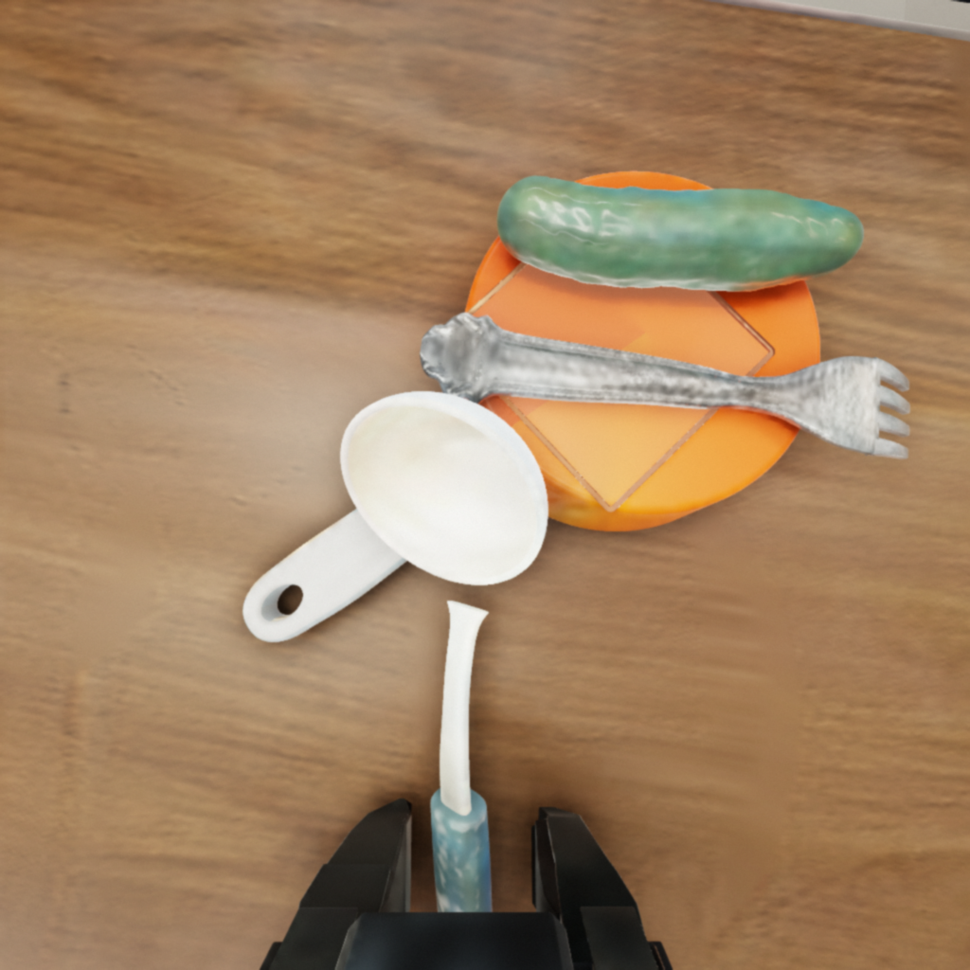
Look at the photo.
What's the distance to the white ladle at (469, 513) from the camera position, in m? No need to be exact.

0.11 meters

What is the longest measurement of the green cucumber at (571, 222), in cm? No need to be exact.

7 centimeters

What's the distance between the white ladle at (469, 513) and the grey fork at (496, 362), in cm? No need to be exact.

4 centimeters

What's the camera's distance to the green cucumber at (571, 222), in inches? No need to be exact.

3 inches

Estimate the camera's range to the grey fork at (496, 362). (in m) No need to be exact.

0.09 meters

